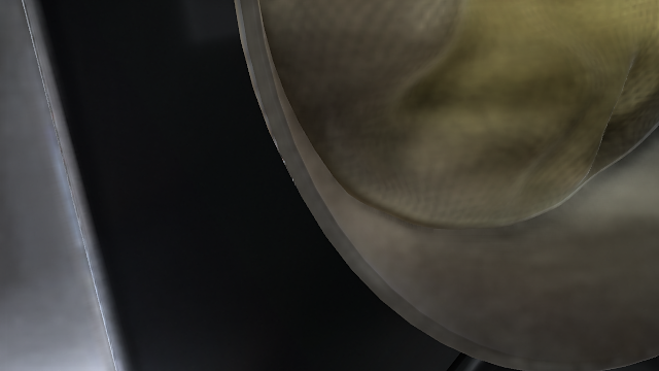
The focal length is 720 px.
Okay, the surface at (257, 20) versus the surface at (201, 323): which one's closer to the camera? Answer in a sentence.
Of the surface at (201, 323) and the surface at (257, 20), the one nearer the lens is the surface at (257, 20).
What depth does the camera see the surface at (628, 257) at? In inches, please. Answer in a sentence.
In this image, the depth of the surface at (628, 257) is roughly 6.3 inches.
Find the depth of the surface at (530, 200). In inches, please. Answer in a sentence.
The range from the camera to the surface at (530, 200) is 6.1 inches.
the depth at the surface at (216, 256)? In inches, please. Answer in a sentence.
The estimated depth of the surface at (216, 256) from the camera is 7.4 inches.
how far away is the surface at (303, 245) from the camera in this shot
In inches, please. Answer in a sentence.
Seen from the camera, the surface at (303, 245) lies at a depth of 7.8 inches.
